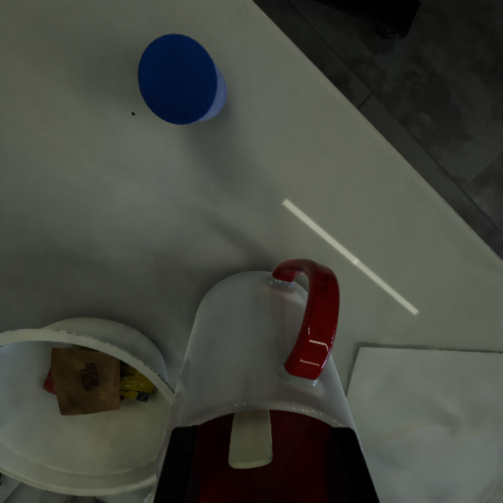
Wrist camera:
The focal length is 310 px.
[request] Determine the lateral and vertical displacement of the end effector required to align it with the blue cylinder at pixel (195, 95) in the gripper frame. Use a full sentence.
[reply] Move the gripper 2.5 cm to the left and 9.6 cm up.
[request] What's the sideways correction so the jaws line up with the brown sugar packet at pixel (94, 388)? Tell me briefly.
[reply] Close to 11.7 cm to the left.
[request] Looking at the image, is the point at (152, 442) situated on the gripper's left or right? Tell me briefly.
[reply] Should be left.
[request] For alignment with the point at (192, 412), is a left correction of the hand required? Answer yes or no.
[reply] yes
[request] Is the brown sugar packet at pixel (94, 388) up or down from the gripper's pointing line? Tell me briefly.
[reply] It's down in the gripper's frame.
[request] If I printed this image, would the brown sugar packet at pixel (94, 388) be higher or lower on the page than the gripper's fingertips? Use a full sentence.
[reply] In the image, the brown sugar packet at pixel (94, 388) appears higher than the gripper's fingertips.
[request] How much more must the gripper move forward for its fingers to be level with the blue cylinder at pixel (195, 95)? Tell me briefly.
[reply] 7.0 cm.
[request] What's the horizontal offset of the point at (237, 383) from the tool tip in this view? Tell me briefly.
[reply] 0.9 cm to the left, approximately.
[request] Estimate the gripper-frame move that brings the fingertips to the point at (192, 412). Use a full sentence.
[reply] Move the gripper 2.7 cm to the left, 1.7 cm down and 2.3 cm forward.
